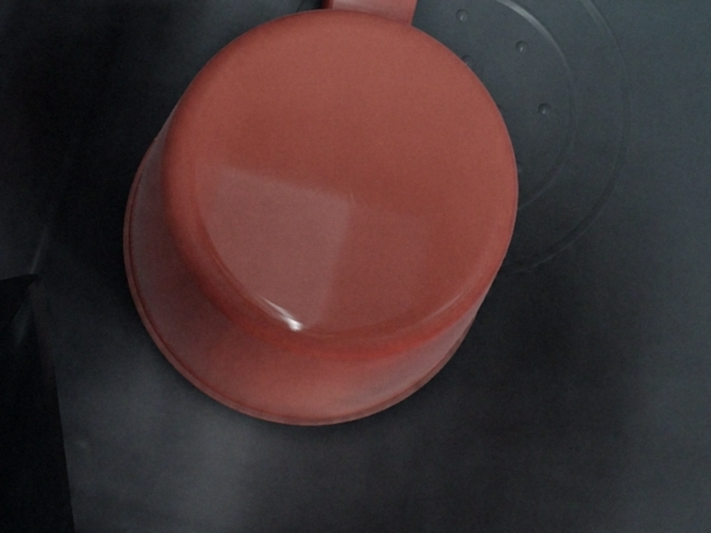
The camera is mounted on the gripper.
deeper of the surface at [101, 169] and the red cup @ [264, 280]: the surface at [101, 169]
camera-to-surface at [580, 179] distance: 17.1 cm
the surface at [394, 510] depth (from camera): 15.8 cm
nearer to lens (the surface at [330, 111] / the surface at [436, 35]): the surface at [330, 111]
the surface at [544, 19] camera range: 17.5 cm
